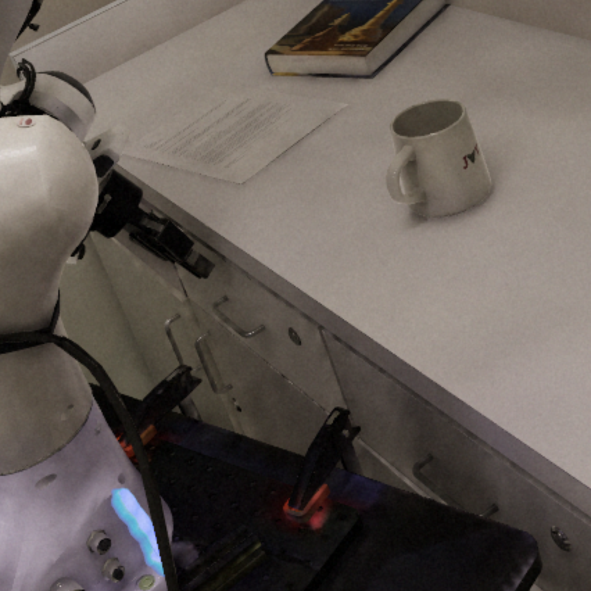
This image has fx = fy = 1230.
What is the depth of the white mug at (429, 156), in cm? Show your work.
Actual span ≈ 13.6 cm
Endpoints: (412, 105), (449, 215)
Span in the image = √((449 − 412)² + (215 − 105)²) = 116 px
Distance = focal length × actual span ÷ span in the image = 1230 × 13.6 ÷ 116 = 144.2 cm
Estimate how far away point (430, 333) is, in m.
1.218
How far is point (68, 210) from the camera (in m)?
0.823
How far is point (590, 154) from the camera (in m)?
1.415
